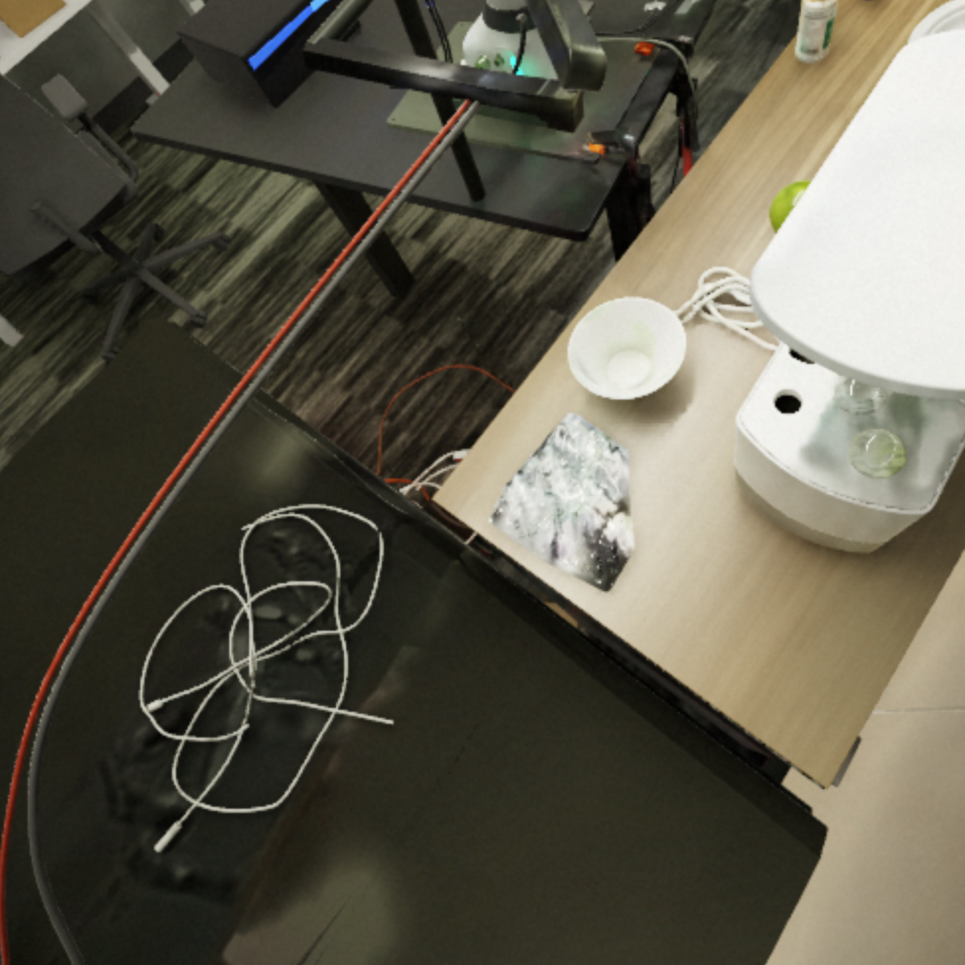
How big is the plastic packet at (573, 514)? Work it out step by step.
True span ≈ 14.3 cm
Edge pixels: (542, 561), (619, 445)
Span in pixels = sqrt((619 - 542)^2 + (561 - 445)^2) = 139 px
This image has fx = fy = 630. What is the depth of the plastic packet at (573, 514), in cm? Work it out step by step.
Distance = focal length * true span / span in pixels = 630 * 14.3 / 139 = 64.8 cm
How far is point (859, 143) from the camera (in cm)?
37.9
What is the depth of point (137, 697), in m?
0.785
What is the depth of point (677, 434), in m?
0.655
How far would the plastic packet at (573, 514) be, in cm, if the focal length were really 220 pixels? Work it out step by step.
Distance = focal length * true span / span in pixels = 220 * 14.3 / 139 = 22.6 cm
